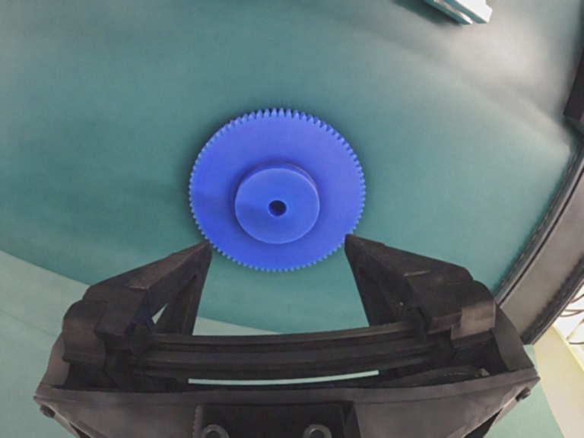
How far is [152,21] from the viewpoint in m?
0.15

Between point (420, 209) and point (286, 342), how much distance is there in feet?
0.61

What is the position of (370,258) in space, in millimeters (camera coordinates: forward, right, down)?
(123, 33, 17)

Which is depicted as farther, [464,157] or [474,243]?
[474,243]

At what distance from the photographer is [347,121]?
192mm

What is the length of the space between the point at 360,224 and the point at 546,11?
25.4cm

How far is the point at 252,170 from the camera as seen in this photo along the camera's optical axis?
0.19 metres

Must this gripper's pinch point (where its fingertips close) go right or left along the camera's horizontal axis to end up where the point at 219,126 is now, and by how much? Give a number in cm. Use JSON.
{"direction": "left", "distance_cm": 4.1}

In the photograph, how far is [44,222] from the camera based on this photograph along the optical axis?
0.714 ft

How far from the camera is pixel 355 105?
18.7 centimetres

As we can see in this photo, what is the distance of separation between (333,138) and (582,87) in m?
0.24

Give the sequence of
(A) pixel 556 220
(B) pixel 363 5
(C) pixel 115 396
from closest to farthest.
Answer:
(C) pixel 115 396 → (B) pixel 363 5 → (A) pixel 556 220

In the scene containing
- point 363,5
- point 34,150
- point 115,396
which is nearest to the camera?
point 115,396

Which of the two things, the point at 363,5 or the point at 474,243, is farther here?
the point at 474,243

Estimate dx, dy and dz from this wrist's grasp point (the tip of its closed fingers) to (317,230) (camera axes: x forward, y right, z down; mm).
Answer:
(57, 26, -6)

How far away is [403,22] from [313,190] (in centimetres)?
13.0

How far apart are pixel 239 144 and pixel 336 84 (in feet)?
0.24

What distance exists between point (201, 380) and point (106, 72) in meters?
0.25

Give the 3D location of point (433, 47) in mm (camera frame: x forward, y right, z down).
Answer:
(166, 96, -117)

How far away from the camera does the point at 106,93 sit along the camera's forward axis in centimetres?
17.0

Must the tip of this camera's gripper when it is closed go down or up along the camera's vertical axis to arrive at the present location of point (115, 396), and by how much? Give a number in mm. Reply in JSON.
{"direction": "down", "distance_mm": 27}

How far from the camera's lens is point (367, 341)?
0.276 feet

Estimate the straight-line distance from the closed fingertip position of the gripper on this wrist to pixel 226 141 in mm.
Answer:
74

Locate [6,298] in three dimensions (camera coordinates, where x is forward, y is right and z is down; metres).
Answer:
(0.185, -0.272, 0.076)

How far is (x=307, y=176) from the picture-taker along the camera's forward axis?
0.19 m

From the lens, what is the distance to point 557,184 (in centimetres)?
22.2

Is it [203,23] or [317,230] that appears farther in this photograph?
[317,230]
